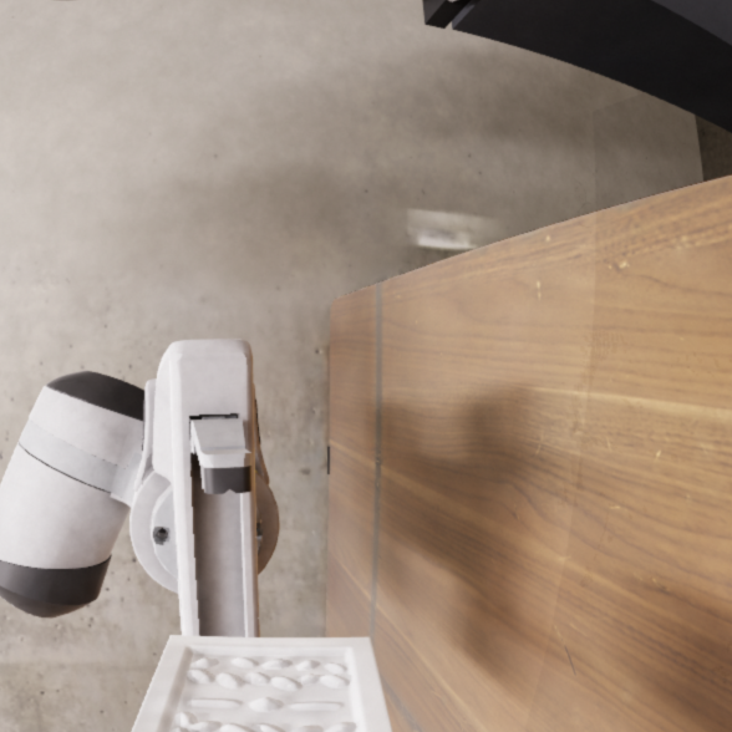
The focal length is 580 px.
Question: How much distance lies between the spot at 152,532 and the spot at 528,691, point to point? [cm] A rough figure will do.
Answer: ~29 cm

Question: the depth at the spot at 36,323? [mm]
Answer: ~758 mm

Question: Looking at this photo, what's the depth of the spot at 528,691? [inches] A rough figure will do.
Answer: ~14 in

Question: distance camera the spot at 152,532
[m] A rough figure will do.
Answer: ~0.29 m

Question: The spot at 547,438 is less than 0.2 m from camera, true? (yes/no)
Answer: no

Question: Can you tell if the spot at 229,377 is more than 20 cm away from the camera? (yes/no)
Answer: yes

